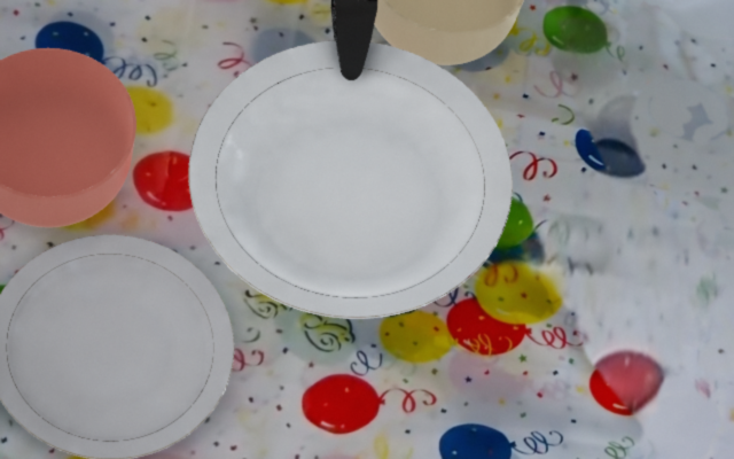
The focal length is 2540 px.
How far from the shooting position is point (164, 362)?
1562 millimetres

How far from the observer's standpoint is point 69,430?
1.529 m

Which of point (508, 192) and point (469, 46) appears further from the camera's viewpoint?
point (469, 46)

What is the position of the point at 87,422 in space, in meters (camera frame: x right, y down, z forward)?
(-0.168, 0.117, 1.535)

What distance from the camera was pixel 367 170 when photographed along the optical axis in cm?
158.3

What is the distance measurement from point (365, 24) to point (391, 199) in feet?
0.357

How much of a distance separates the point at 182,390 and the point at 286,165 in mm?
154

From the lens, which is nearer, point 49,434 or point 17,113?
point 49,434

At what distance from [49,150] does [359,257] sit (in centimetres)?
22.2

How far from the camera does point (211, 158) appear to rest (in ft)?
5.090

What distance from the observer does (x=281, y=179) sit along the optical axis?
1575 millimetres

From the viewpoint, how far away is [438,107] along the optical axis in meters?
1.586

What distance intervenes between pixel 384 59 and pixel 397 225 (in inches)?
4.29

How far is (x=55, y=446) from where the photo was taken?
151.9cm

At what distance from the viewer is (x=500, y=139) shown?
5.140ft

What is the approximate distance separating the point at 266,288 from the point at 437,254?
0.112 meters

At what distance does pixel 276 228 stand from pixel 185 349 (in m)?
0.094

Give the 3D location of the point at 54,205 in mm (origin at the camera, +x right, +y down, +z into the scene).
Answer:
(-192, -14, 1561)

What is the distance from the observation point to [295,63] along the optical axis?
1.589m

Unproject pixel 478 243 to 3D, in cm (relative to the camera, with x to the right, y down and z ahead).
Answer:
(6.7, 0.9, 153.3)
